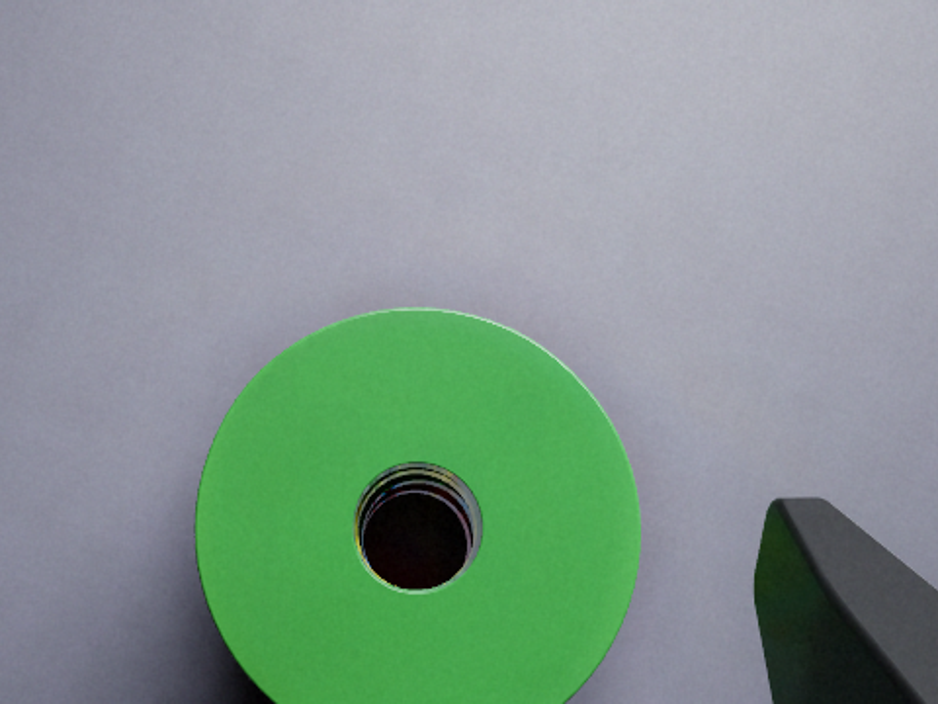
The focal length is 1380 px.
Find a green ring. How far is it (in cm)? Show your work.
Position in the image: (401, 368)
Endpoints: (195, 505), (638, 505)
Apparent size = 638 − 195 = 443 px
True size ≈ 4.4 cm
Depth = focal length × true size / apparent size = 1380 × 4.4 / 443 = 13.7 cm
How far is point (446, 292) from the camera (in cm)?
17.4
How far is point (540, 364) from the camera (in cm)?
13.9
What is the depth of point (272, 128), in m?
0.18
